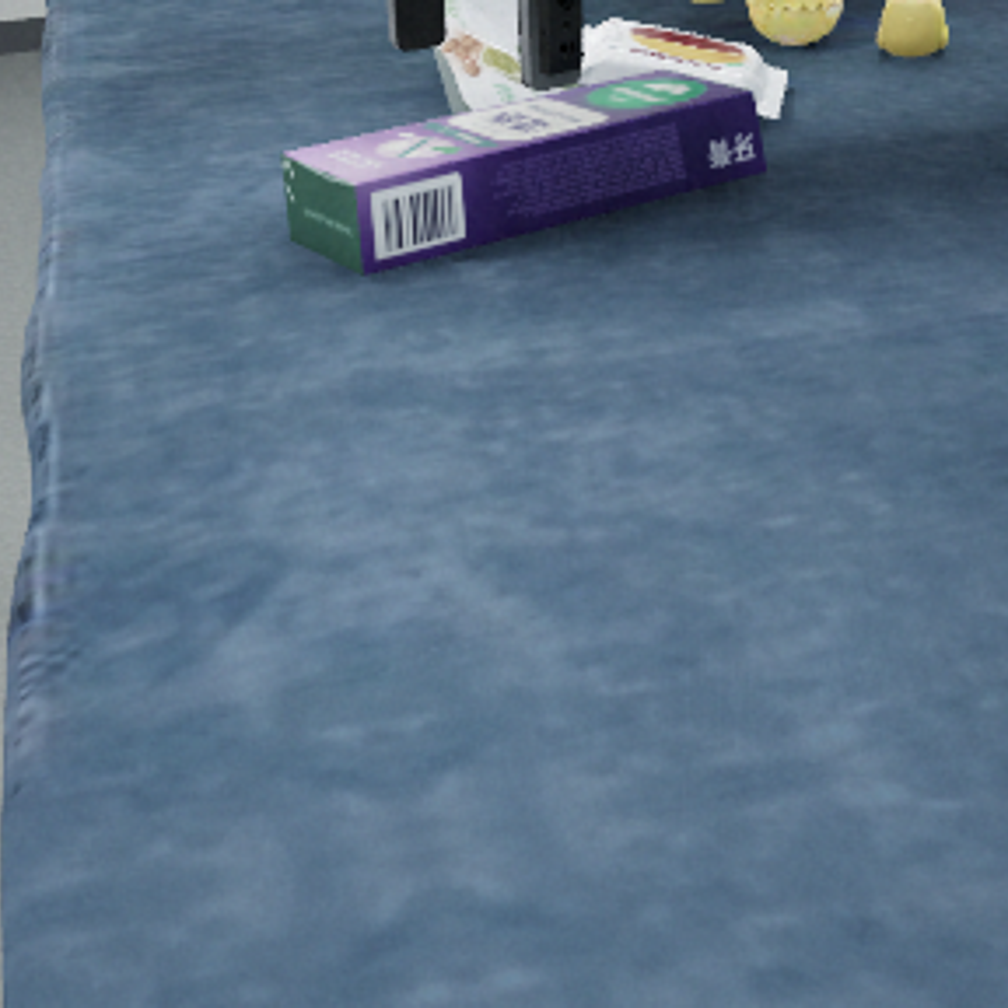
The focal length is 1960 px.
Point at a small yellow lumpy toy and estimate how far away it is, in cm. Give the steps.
Position in the image: (908, 29)
Endpoints: (879, 28), (948, 28)
Apparent size = 948 − 879 = 69 px
Actual size ≈ 3.2 cm
Depth = focal length × actual size / apparent size = 1960 × 3.2 / 69 = 90.9 cm
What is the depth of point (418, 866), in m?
0.37
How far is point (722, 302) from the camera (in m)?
0.65
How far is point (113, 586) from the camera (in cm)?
49.0
